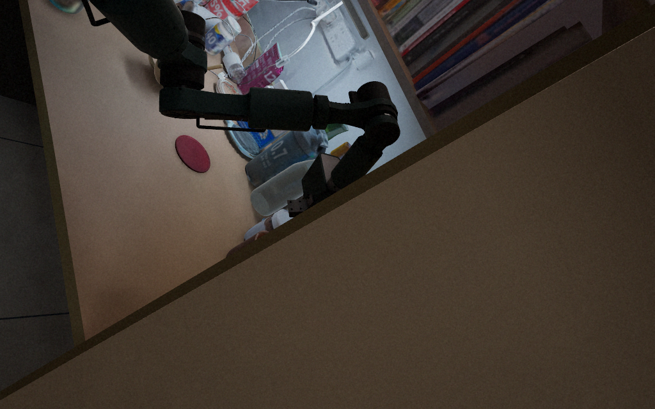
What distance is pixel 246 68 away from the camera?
1.324m

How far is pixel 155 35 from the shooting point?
464 mm

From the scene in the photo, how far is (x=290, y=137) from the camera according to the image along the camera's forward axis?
1053mm

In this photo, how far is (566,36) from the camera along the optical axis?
0.733 meters

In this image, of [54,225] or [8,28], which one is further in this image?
[54,225]

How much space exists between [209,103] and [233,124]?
0.521 metres

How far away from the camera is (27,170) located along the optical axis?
4.797 ft

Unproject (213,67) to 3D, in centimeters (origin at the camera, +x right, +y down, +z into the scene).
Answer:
(-25.8, -31.2, 101.9)

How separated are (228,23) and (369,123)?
72.9 centimetres

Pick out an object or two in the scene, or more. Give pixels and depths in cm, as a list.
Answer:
- red round coaster [185, 152]: 95.4 cm

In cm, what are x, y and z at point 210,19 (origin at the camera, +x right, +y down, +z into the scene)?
(-32.8, -52.0, 125.7)

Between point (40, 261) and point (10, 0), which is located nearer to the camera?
point (10, 0)

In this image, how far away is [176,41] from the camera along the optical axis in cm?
50.5

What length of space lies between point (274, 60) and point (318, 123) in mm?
664

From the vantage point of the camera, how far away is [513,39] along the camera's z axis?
2.504 feet

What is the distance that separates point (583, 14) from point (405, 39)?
12.45 inches

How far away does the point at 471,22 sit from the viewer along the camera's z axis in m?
0.849

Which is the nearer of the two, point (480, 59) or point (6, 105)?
point (480, 59)
